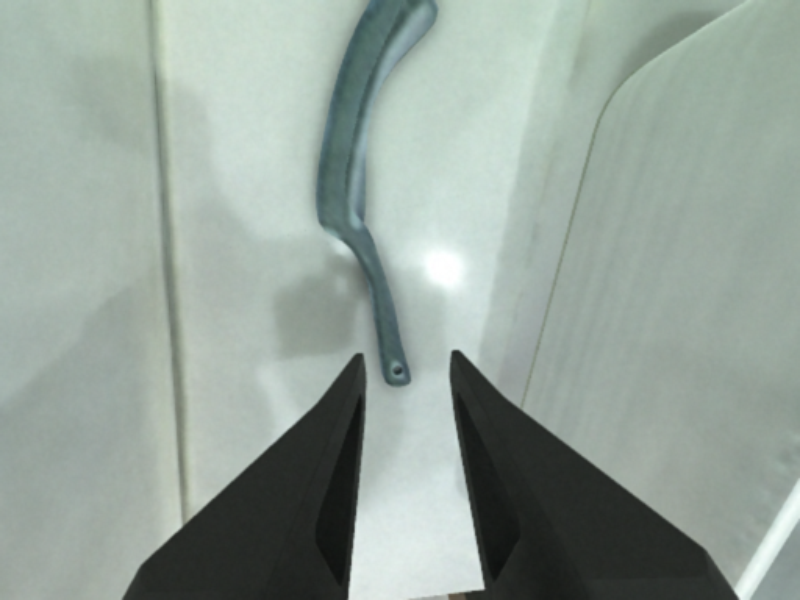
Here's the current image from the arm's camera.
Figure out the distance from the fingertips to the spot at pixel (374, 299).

7.8 cm

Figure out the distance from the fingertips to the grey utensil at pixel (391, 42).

16.3 cm

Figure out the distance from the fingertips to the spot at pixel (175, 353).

15.6 cm

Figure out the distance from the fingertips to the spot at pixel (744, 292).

12.7 cm

